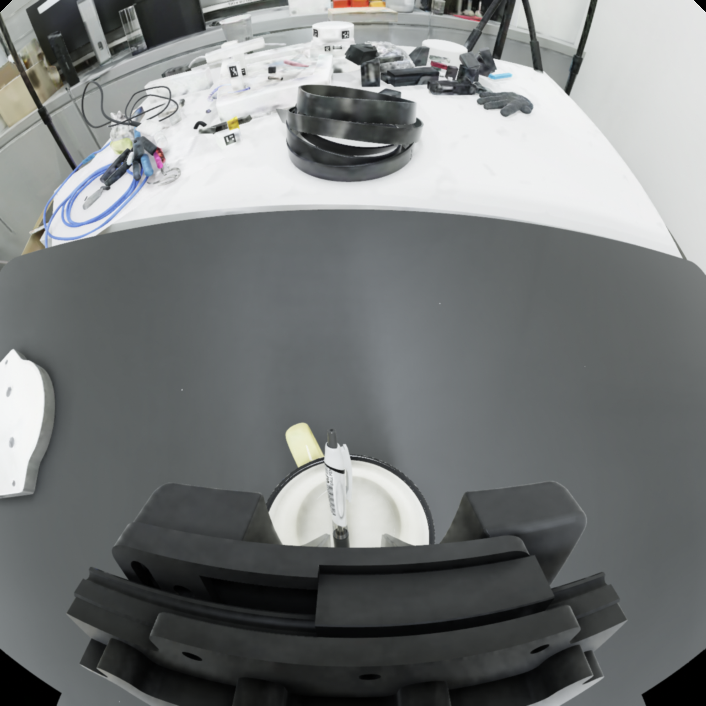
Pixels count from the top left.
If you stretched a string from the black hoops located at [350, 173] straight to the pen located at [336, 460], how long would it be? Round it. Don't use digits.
Thirty-eight centimetres
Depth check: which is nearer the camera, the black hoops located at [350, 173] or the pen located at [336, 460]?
The pen
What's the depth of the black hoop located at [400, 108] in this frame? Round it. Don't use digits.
Thirty-seven centimetres
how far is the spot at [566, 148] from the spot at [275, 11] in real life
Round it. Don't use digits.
One hundred twenty-nine centimetres
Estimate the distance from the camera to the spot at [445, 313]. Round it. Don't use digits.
Thirty-two centimetres
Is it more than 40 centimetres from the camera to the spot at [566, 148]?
Yes
